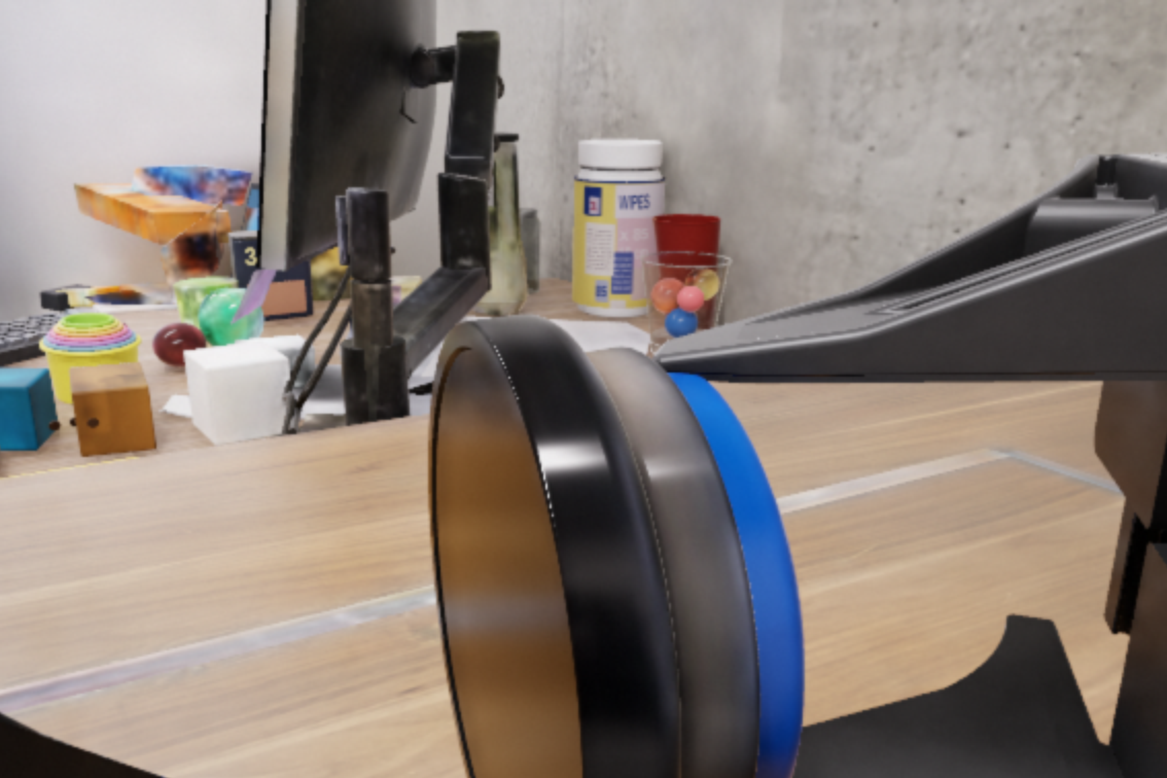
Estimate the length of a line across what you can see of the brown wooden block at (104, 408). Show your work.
True size ~ 5.4 cm
Opposite edges: (74, 412), (149, 404)
Size in the image = sqrt((149 - 74)**2 + (412 - 404)**2) = 75 px
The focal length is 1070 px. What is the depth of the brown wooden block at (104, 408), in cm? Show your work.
Depth = focal length * true size / size in the image = 1070 * 5.4 / 75 = 77.0 cm
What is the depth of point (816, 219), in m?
1.114
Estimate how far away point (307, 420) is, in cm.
85.3
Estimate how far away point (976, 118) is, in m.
0.927
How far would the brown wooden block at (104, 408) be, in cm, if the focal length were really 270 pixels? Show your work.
Depth = focal length * true size / size in the image = 270 * 5.4 / 75 = 19.4 cm
